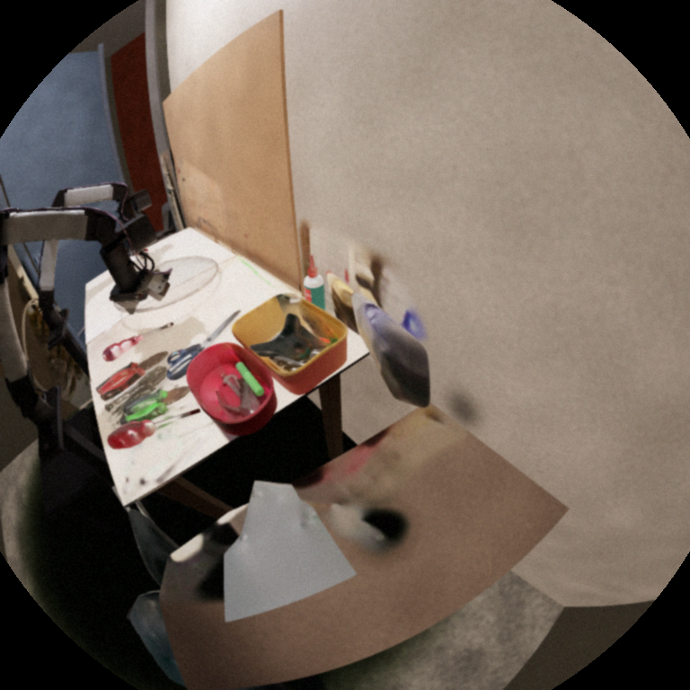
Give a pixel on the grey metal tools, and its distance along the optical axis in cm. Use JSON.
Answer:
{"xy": [245, 411], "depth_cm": 42.7}

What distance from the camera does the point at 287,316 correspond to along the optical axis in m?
0.551

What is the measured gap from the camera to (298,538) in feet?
1.022

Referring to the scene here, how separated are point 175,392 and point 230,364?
12.3cm

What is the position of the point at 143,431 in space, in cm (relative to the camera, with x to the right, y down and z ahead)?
(-34.1, 14.7, 36.6)

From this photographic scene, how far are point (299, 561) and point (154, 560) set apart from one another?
310mm

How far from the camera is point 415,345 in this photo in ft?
1.380

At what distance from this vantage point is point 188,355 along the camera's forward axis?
50.8cm

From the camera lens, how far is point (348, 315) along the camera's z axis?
0.534 metres

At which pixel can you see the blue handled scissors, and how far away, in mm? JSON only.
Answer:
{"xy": [185, 353], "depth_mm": 513}

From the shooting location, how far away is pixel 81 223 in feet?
0.991

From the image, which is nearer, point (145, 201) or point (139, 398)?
point (139, 398)

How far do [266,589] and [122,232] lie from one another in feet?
2.169

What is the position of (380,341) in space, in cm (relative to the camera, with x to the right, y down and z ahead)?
(5.7, -0.5, 44.2)

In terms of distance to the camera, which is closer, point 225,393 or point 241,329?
point 225,393

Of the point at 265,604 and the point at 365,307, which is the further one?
the point at 365,307

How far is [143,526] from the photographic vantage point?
361 millimetres

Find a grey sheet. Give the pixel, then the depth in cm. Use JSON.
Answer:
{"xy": [258, 582], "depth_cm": 26.8}

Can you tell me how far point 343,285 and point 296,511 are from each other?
0.390 m

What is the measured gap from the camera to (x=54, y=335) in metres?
0.544

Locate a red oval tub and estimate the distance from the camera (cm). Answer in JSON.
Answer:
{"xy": [207, 370], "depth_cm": 48.5}
